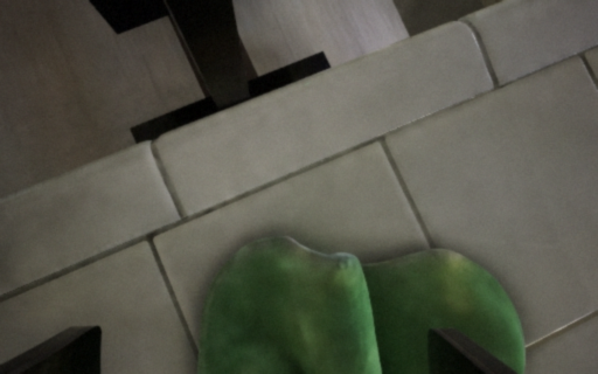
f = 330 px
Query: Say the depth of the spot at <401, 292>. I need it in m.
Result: Roughly 0.132 m from the viewpoint.
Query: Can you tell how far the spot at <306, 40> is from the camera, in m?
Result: Approximately 1.119 m.
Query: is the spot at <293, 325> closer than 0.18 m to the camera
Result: Yes.
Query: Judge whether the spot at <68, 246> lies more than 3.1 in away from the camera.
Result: Yes.
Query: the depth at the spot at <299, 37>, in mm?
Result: That's 1119 mm.
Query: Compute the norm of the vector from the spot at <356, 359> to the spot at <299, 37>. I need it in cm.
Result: The distance is about 116.1 cm.
